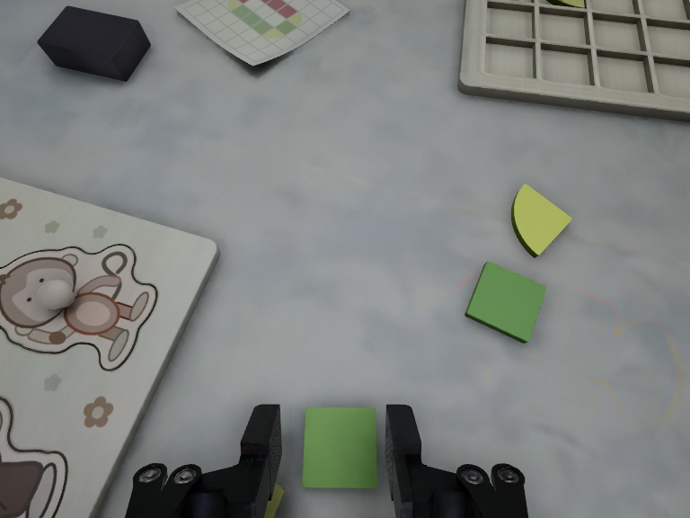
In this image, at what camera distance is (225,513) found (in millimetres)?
93

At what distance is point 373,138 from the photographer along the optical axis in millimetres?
192

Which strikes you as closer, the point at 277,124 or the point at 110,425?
the point at 110,425

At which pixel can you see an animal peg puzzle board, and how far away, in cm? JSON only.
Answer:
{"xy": [98, 429], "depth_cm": 13.6}

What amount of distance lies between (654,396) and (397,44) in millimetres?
206

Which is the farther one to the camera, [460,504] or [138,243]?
[138,243]

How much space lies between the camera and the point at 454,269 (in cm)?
16.5

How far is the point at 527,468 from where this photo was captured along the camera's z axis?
0.447 feet

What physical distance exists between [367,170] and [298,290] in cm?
6.7

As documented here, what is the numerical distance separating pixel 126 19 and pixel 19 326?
16.2 cm

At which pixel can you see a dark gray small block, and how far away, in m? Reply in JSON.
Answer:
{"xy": [76, 50], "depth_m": 0.194}

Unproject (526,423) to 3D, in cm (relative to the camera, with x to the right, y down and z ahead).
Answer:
(6.7, 6.0, 14.2)

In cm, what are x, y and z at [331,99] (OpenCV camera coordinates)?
(-0.7, -8.3, 20.1)

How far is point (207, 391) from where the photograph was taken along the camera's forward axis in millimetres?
146

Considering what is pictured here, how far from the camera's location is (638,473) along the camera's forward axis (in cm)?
13.6

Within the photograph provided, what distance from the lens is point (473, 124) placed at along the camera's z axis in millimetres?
195

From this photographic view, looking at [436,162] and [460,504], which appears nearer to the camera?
[460,504]

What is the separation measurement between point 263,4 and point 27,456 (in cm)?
24.7

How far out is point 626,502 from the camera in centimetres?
13.2
